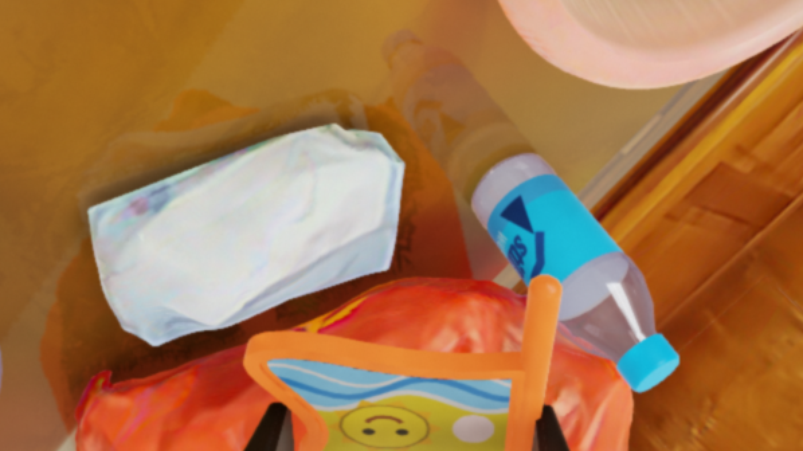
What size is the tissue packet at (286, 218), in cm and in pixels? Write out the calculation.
Actual size ≈ 14.5 cm
Edges: (102, 284), (402, 178)
Size in the image = √((402 - 102)² + (284 - 178)²) = 318 px
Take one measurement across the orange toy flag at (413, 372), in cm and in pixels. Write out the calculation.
Actual size ≈ 4.6 cm
Edges: (243, 362), (546, 381)
Size in the image = √((546 - 243)² + (381 - 362)²) = 304 px
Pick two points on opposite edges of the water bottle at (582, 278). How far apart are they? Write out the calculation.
Actual size ≈ 13.5 cm
Edges: (496, 163), (633, 346)
Size in the image = √((633 - 496)² + (346 - 163)²) = 229 px
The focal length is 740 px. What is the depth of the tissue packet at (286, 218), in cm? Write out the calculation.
Depth = focal length · actual size / size in the image = 740 · 14.5 / 318 = 33.7 cm
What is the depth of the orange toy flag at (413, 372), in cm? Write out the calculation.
Depth = focal length · actual size / size in the image = 740 · 4.6 / 304 = 11.2 cm
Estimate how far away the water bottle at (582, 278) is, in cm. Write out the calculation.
Depth = focal length · actual size / size in the image = 740 · 13.5 / 229 = 43.6 cm
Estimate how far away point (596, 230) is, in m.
0.430
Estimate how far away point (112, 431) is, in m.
0.380
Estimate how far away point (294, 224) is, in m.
0.350
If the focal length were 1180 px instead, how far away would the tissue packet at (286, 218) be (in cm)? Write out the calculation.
Depth = focal length · actual size / size in the image = 1180 · 14.5 / 318 = 53.8 cm
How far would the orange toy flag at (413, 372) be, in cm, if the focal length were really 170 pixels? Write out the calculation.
Depth = focal length · actual size / size in the image = 170 · 4.6 / 304 = 2.6 cm
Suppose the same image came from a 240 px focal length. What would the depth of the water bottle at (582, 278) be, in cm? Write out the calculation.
Depth = focal length · actual size / size in the image = 240 · 13.5 / 229 = 14.1 cm
